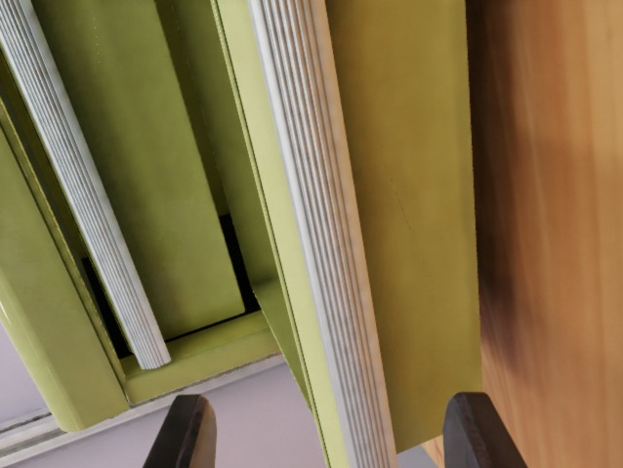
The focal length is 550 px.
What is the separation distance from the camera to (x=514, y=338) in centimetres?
19.9

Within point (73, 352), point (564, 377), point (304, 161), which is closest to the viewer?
point (304, 161)

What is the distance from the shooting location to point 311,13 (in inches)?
4.04

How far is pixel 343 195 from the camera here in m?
0.12

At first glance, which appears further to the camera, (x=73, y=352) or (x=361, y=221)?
(x=73, y=352)

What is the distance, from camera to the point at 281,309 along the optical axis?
0.26 metres

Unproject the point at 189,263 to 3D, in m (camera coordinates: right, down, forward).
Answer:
(-0.057, 0.014, 0.256)

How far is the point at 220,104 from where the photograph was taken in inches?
9.60

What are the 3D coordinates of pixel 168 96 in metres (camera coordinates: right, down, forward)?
(-0.058, -0.056, 0.224)

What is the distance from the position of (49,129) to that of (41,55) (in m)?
0.03

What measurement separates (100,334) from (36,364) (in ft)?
0.09

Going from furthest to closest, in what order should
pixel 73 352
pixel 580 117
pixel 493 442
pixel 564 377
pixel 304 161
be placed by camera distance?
1. pixel 73 352
2. pixel 564 377
3. pixel 580 117
4. pixel 304 161
5. pixel 493 442

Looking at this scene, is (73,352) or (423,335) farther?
(73,352)

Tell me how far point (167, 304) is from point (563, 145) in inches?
7.38

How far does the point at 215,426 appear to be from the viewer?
97 mm

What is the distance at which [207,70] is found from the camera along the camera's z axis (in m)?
0.24

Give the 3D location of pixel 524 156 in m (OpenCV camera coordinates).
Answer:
(0.063, -0.023, 0.161)

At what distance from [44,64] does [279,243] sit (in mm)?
117

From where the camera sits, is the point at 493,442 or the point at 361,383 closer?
the point at 493,442

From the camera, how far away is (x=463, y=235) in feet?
0.52

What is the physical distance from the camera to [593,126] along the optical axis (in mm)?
132

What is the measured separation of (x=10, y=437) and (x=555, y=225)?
52.9 cm

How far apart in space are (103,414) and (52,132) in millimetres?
129
